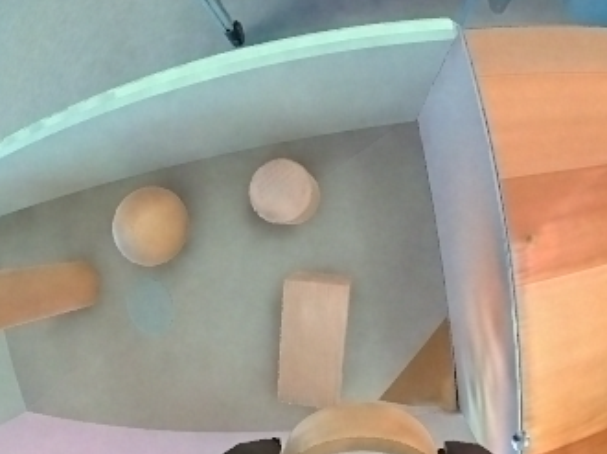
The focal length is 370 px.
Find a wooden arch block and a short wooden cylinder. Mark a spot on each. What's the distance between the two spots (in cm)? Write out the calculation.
Wooden arch block: at (313, 320), depth ≈ 15.8 cm
Short wooden cylinder: at (284, 201), depth ≈ 16.0 cm
Gap in the image plane ≈ 5.4 cm
Depth gap = 16.0 - 15.8 = 0.2 cm
Straight-line distance = sqrt(gap in the image plane^2 + depth gap^2) = sqrt(5.4^2 + 0.2^2) = 5.4 cm
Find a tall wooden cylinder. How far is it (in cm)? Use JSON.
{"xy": [34, 291], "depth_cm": 13.3}
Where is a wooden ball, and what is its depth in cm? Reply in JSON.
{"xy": [137, 234], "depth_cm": 15.0}
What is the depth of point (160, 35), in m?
0.652
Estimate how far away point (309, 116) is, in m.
0.157
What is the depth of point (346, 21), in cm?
64.5
